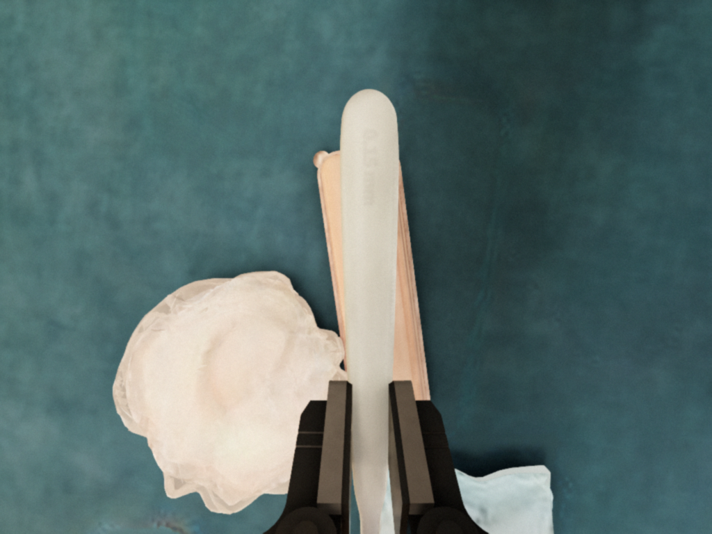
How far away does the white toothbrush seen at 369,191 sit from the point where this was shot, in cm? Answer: 10.7 cm, roughly.
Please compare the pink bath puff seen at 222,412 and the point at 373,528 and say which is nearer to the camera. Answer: Going with the point at 373,528.
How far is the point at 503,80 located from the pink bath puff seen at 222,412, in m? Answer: About 0.237 m apart.
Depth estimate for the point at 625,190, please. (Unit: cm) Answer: The point at 625,190 sits about 23.2 cm away.
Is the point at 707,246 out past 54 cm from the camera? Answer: no
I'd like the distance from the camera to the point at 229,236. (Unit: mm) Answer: Somewhere near 265 mm.
